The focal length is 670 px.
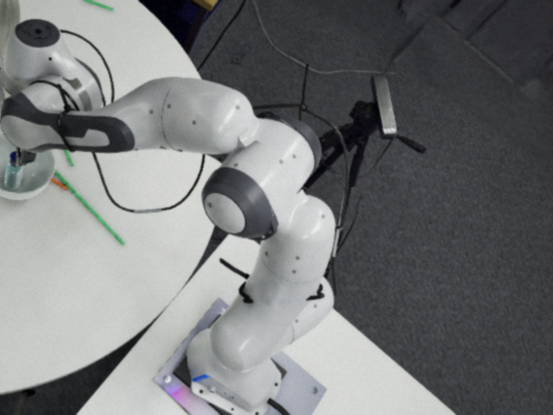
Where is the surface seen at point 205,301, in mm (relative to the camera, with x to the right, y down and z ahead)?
(-164, 217, 1541)

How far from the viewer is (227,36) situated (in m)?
2.876

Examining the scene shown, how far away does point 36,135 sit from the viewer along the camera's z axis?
1.031 m

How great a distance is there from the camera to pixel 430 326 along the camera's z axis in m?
2.653

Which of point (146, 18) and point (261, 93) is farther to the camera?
point (261, 93)

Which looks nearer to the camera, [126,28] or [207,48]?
[126,28]

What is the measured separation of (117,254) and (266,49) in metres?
1.672

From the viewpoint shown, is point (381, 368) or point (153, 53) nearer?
point (381, 368)

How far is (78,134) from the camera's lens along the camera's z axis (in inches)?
39.24

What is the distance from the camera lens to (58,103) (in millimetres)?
1058

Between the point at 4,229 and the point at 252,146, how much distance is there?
74.7cm

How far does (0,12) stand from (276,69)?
5.201 ft

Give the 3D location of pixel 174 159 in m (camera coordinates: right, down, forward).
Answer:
(-0.256, -0.119, 1.660)

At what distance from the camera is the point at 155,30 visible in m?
1.807

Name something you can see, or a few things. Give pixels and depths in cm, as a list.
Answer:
- small teal bottle (13,183): 143.0 cm

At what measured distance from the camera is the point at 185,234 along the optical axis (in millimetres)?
1586

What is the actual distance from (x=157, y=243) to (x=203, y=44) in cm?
147.6

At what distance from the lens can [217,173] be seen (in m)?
0.912
